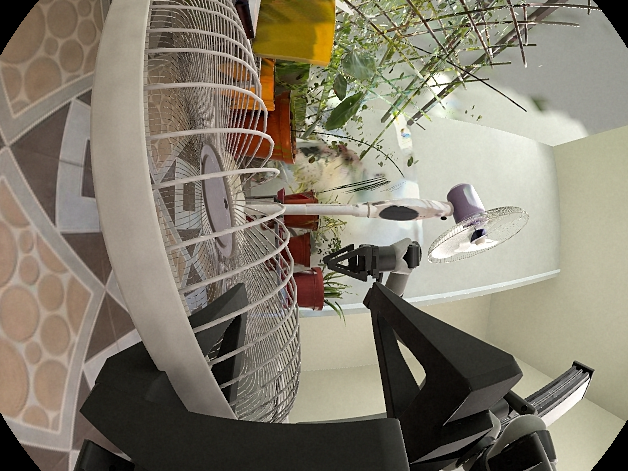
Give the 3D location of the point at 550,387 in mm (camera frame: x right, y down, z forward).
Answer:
(754, 489, 430)

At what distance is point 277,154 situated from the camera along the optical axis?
2.817ft

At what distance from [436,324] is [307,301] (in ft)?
3.534

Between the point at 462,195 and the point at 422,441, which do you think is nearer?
the point at 422,441

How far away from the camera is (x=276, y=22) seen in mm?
352

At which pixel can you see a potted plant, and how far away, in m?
(344, 112), 0.615 m

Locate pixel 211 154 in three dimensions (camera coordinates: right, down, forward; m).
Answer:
(-0.097, -0.076, 0.214)

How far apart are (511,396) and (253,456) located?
0.692m

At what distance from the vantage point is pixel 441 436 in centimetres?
4.5

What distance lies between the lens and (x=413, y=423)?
0.199 ft

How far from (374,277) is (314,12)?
0.533 meters

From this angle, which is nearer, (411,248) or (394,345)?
(394,345)

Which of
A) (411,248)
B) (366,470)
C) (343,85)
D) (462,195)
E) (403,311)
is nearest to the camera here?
(366,470)

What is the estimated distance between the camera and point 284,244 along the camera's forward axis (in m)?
0.071

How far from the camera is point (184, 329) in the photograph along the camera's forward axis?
46 mm

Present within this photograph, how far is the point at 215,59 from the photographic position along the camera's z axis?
0.482 ft

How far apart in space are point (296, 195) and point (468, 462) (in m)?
1.092

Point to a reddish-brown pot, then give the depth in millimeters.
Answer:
(306, 287), 1103 millimeters

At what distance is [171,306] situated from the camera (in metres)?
0.044
